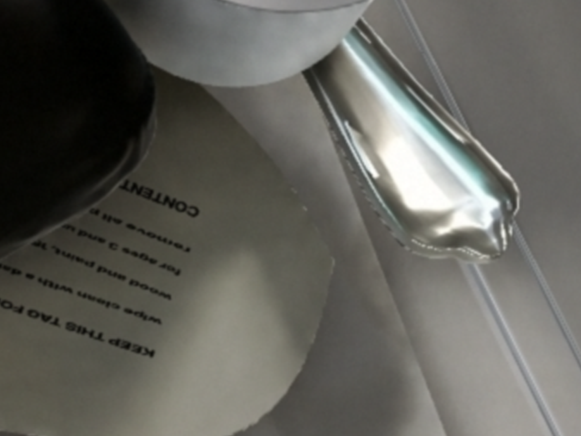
Q: What distance is there between the point at 428,247 and the metal utensil at 438,174? Reply in plain English.
A: That's roughly 1.2 cm.
Q: What's the camera depth reading for the metal utensil at 438,174? Reply in plain English.
A: Around 55.6 cm.
Q: Checking: how far is the point at 99,369 from my camera right now? Reply in plain English.
A: 55.7 cm.
Q: Tell me the distance from the viewpoint to the point at 259,178. Reply in plain English.
A: That's 56.6 cm.
